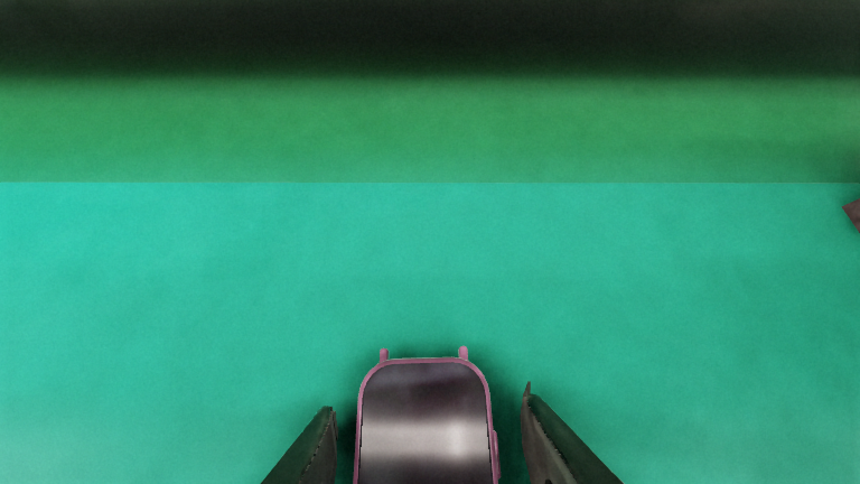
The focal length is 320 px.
In the end effector's frame, where vertically is pixel [421, 363] compared with the gripper's line of pointing? Answer in mm.
Answer: 14 millimeters up
Measure how far pixel [852, 206] sits above or below the gripper's centerline in the wrist view. Answer in mm.
Answer: 44 millimeters up
Does pixel [852, 206] lie on the left-hand or right-hand side of the gripper?
Answer: Right
Which side of the fingers is pixel [859, 232] on, and how far over? Answer in mm.
Answer: 169 millimeters right
Depth of pixel [852, 206] from the viewer? Answer in mm.
Answer: 126 millimeters
